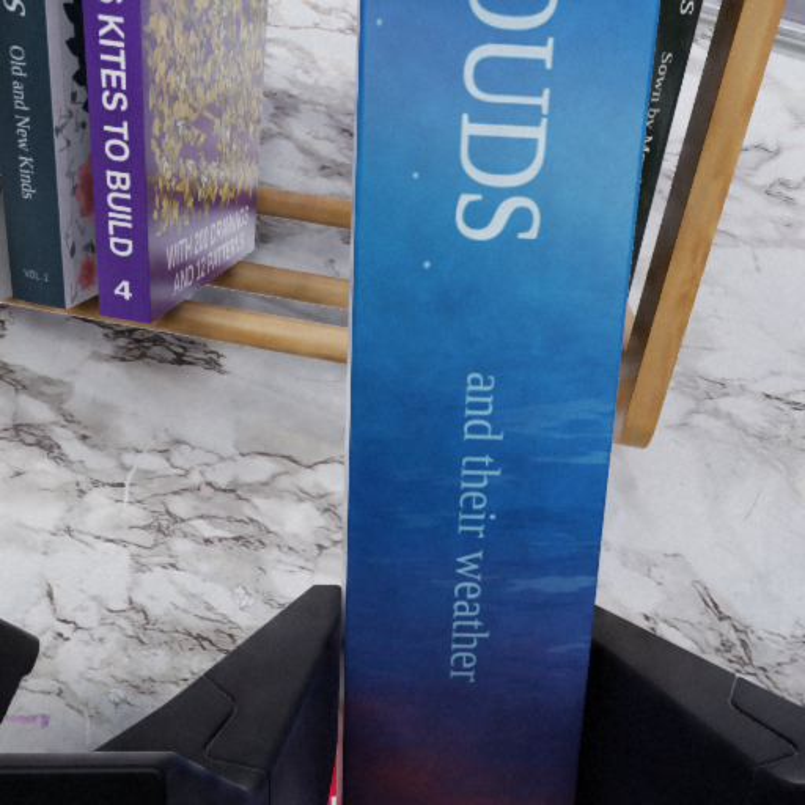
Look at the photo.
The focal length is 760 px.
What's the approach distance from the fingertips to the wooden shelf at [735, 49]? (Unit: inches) Around 5.0 inches to go.
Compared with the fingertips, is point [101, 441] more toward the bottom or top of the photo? Point [101, 441] is nearer the top of the photo than the fingertips.
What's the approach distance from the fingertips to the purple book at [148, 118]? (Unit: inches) Around 6.9 inches to go.
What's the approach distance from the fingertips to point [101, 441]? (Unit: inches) Around 11.1 inches to go.
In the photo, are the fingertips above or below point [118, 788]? In the photo, the fingertips are above point [118, 788].
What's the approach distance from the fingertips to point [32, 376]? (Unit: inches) Around 12.0 inches to go.
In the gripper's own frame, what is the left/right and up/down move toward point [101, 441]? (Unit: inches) It's 5.4 inches to the left and 1.9 inches down in the gripper's frame.
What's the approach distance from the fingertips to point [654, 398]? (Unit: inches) Around 5.9 inches to go.
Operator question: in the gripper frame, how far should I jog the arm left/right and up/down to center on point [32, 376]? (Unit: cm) To center point [32, 376] on the tool axis, the gripper moves 17.8 centimetres to the left and 2.0 centimetres down.
